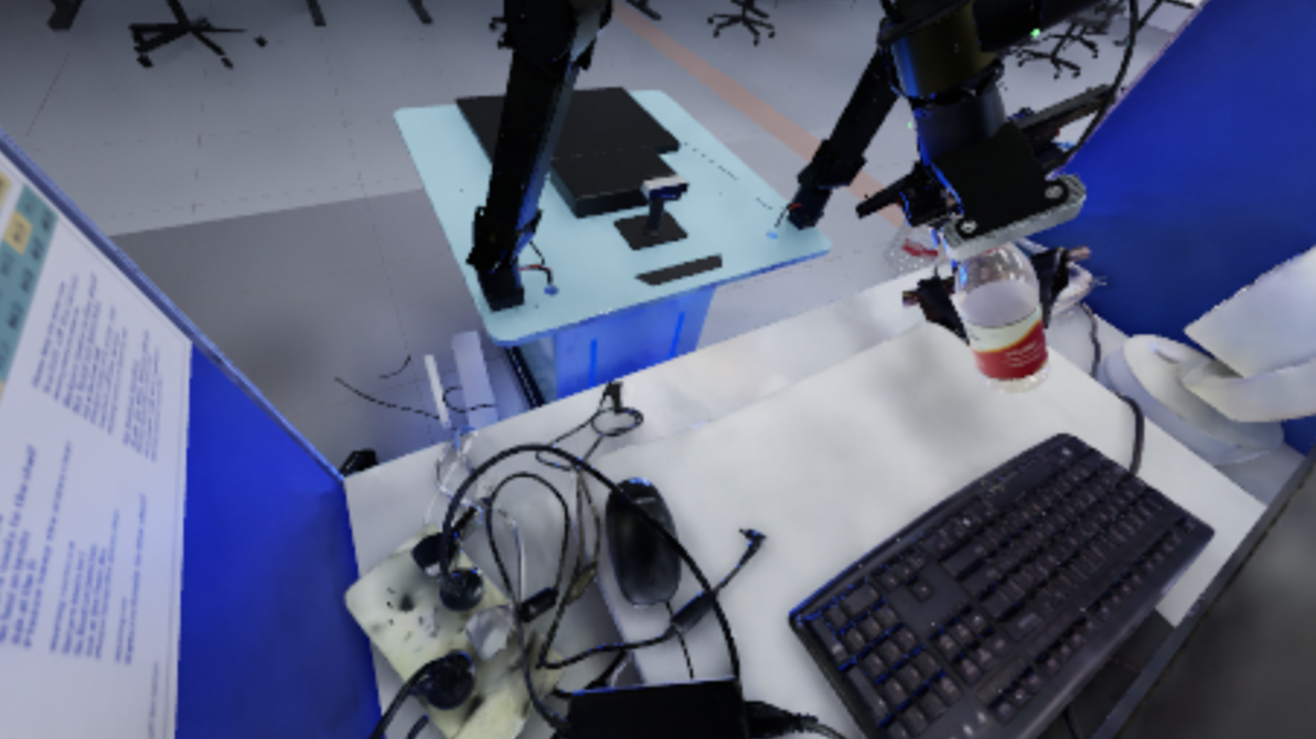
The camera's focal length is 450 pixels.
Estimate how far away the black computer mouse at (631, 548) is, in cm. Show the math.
Actual span ≈ 5.1 cm
Endpoints: (608, 554), (666, 540)
Span in the image = √((666 − 608)² + (554 − 540)²) = 60 px
Distance from the camera = focal length × actual span ÷ span in the image = 450 × 5.1 ÷ 60 = 38.2 cm
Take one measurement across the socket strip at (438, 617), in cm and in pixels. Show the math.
Actual span ≈ 18.3 cm
Endpoints: (390, 555), (522, 727)
Span in the image = √((522 − 390)² + (727 − 555)²) = 217 px
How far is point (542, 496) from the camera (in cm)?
48.4
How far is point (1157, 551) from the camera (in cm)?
42.7
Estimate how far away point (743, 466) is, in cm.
47.1
